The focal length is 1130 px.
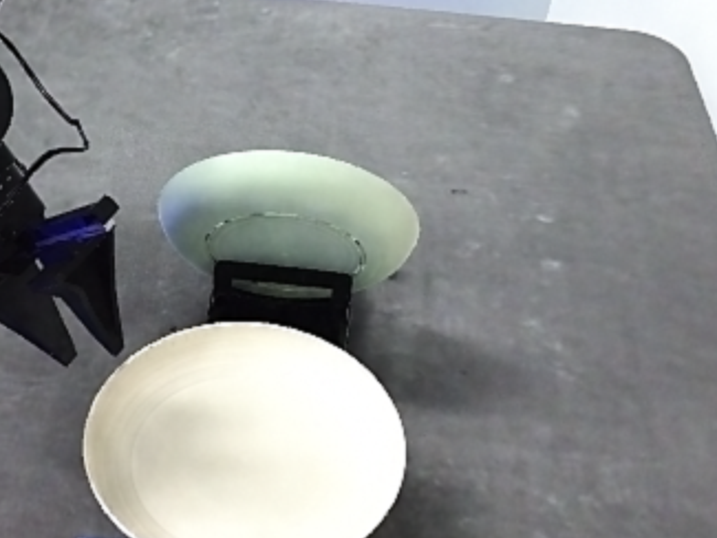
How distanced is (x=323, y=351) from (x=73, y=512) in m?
0.203

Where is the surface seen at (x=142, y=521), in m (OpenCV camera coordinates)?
(-0.128, 0.150, 0.663)

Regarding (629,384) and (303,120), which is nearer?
(629,384)

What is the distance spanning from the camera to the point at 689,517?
0.822 metres

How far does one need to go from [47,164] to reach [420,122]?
0.372 metres

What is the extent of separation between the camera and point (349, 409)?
0.744m

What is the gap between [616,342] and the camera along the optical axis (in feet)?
3.101

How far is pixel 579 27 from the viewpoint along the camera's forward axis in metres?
1.324

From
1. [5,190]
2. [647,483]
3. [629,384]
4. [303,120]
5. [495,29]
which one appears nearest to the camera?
[5,190]

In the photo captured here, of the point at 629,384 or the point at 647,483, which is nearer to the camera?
the point at 647,483

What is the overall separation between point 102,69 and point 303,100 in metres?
0.210

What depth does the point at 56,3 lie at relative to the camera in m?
1.240

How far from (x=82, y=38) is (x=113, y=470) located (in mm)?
645

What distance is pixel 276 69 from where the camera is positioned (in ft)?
3.905

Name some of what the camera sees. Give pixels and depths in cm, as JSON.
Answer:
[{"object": "green plate", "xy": [232, 197], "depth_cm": 77.3}, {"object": "cream plate", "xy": [263, 479], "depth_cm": 69.8}]

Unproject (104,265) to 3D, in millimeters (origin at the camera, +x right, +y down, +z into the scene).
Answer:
(-153, -2, 672)

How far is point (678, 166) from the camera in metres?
1.141

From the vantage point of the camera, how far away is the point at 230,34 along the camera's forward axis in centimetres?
123.2
